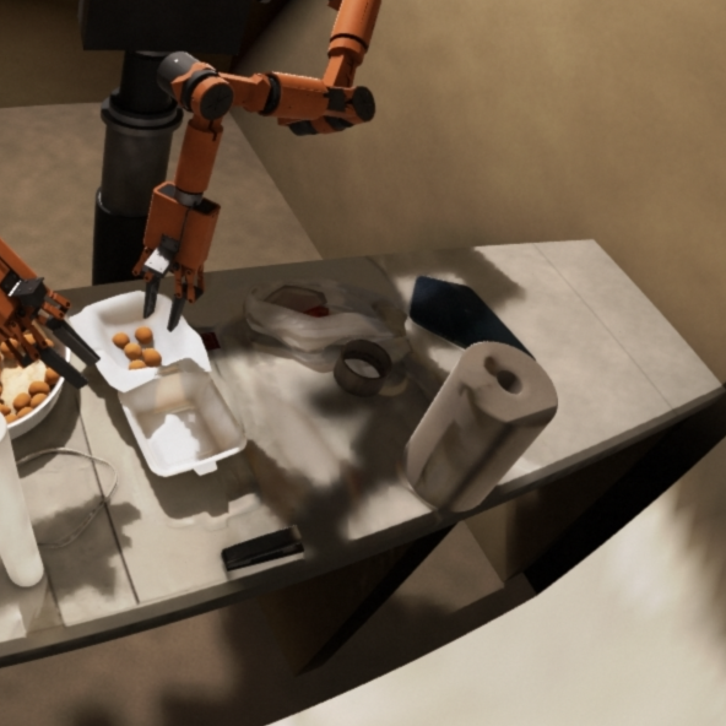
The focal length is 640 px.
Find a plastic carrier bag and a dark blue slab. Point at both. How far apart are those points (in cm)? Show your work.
Plastic carrier bag: pixel (297, 293), depth ≈ 109.3 cm
Dark blue slab: pixel (453, 324), depth ≈ 120.0 cm
Offset across the image ≈ 28.5 cm
Depth offset = 120.0 − 109.3 = 10.7 cm
Distance = √(offset across the image² + depth offset²) = √(28.5² + 10.7²) = 30.4 cm
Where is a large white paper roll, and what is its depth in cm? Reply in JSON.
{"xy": [466, 443], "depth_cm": 80.9}
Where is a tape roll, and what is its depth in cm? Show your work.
Pixel: (358, 383)
Edges: (338, 356), (386, 380)
Size in the image = √((386 − 338)² + (380 − 356)²) = 54 px
Actual size ≈ 8.4 cm
Distance from the camera = focal length × actual size / size in the image = 640 × 8.4 / 54 = 99.6 cm
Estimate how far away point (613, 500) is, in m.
1.742
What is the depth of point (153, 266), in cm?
76.0
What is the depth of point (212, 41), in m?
0.999
